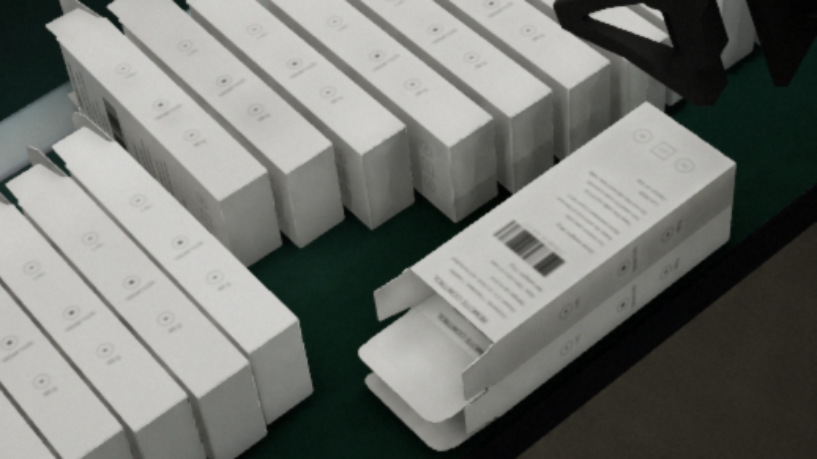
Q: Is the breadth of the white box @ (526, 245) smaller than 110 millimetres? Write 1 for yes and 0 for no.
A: 1
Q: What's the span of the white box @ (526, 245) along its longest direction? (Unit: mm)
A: 200 millimetres
